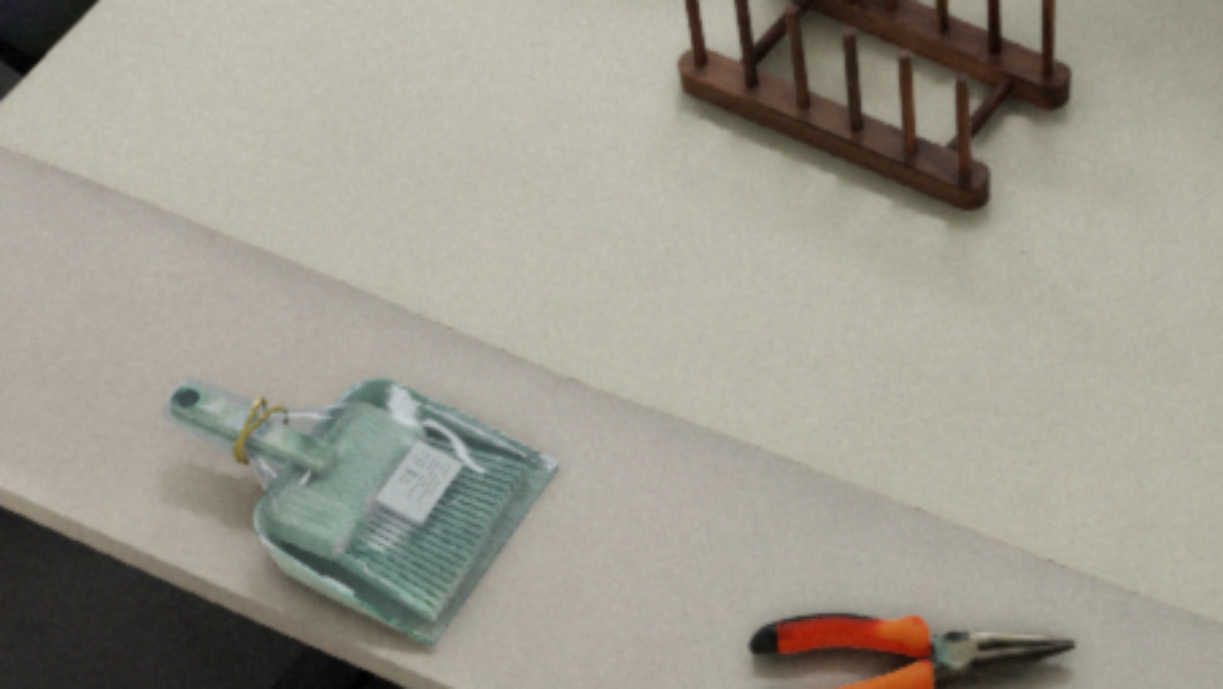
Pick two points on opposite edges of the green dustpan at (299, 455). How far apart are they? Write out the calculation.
Actual size ≈ 20.4 cm
Edge pixels: (170, 391), (499, 556)
Size in pixels = √((499 - 170)² + (556 - 391)²) = 368 px
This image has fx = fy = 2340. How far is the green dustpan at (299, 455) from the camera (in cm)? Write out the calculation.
Depth = focal length × actual size / size in pixels = 2340 × 20.4 / 368 = 129.7 cm
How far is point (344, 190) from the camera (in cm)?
140.2
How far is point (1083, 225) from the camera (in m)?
1.363
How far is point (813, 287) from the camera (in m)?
1.342
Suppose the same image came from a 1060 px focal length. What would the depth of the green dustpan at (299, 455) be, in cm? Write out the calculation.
Depth = focal length × actual size / size in pixels = 1060 × 20.4 / 368 = 58.8 cm
